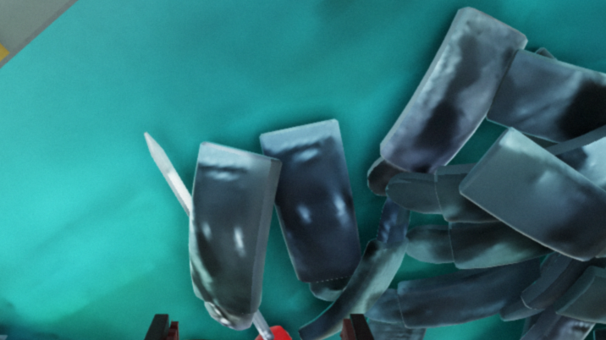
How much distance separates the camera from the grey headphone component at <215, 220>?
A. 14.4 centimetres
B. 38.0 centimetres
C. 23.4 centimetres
C. 23.4 centimetres

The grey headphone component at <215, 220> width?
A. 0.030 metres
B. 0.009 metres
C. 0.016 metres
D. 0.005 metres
A. 0.030 metres

